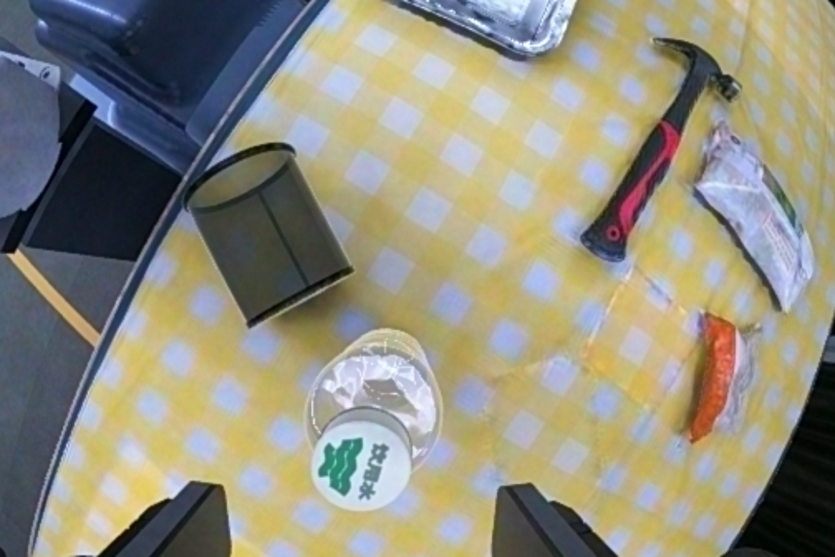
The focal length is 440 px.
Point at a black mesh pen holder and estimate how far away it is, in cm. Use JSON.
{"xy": [272, 224], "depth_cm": 25.2}
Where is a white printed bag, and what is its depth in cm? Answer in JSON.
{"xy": [754, 211], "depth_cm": 30.5}
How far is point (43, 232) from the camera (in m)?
0.35
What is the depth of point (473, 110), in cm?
34.0
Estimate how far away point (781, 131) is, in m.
0.34
